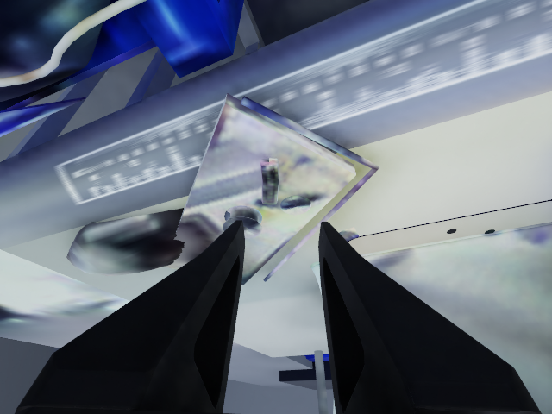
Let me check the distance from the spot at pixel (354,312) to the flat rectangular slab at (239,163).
0.076 metres

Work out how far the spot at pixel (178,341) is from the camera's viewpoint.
0.052 metres

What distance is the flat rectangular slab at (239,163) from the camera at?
0.117 metres

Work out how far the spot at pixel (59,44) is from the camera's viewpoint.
0.089 metres

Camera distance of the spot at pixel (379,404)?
0.052 metres

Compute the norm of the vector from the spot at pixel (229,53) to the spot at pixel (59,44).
0.061 metres

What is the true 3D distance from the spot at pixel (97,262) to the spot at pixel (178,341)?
0.147 metres

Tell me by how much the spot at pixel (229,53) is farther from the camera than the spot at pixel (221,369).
0.031 metres

